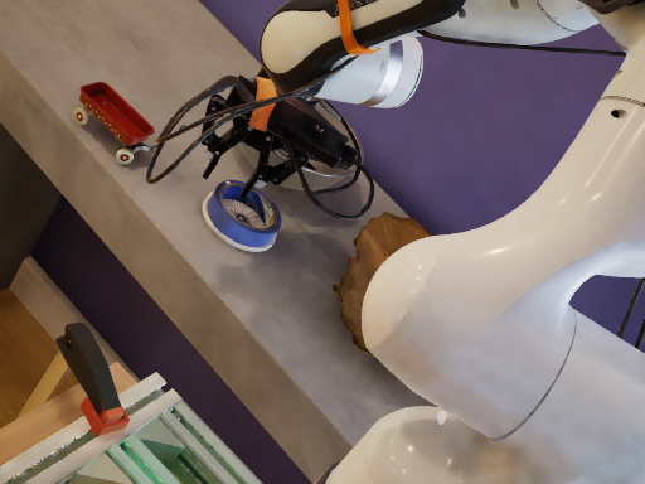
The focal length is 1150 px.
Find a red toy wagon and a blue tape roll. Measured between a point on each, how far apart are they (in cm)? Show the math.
Red toy wagon: at (135, 125), depth ≈ 144.4 cm
Blue tape roll: at (217, 217), depth ≈ 141.1 cm
Gap in the image plane ≈ 15.8 cm
Depth gap = 144.4 - 141.1 = 3.3 cm
Total distance = √(gap in the image plane² + depth gap²) = √(15.8² + 3.3²) = 16.1 cm
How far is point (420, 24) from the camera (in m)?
1.046
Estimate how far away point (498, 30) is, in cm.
103.7
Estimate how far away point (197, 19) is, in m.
1.781
